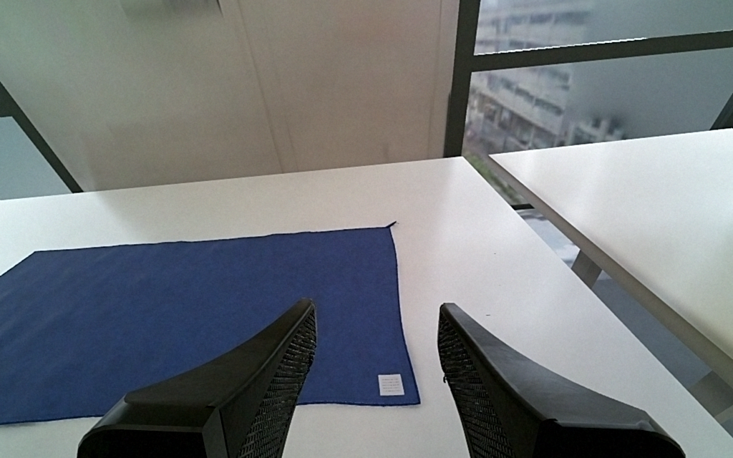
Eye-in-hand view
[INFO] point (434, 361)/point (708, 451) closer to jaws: point (434, 361)
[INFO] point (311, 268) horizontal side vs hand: left
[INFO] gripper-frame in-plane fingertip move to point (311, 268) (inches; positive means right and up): [-4, -4]
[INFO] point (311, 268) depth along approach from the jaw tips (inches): 11
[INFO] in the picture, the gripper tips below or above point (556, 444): above
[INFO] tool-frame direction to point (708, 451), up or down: down
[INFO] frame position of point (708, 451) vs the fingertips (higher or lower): lower
